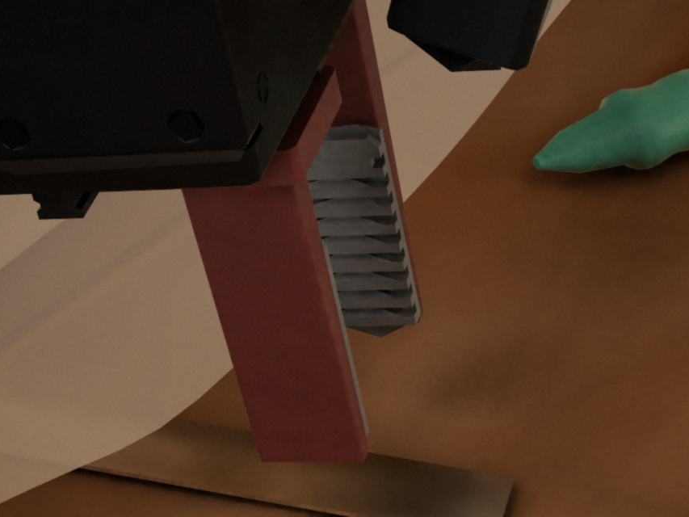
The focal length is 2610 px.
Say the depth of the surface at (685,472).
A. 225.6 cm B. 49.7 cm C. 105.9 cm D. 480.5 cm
B. 49.7 cm
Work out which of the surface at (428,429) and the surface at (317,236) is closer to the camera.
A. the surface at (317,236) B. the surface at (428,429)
A. the surface at (317,236)
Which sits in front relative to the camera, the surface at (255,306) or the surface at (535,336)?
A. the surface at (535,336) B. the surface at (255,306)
B. the surface at (255,306)
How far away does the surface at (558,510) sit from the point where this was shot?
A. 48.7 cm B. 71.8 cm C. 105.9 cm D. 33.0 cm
A. 48.7 cm
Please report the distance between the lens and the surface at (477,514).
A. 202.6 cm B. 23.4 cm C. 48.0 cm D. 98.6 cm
C. 48.0 cm
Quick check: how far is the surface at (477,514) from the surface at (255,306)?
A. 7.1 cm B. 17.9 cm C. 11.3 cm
A. 7.1 cm
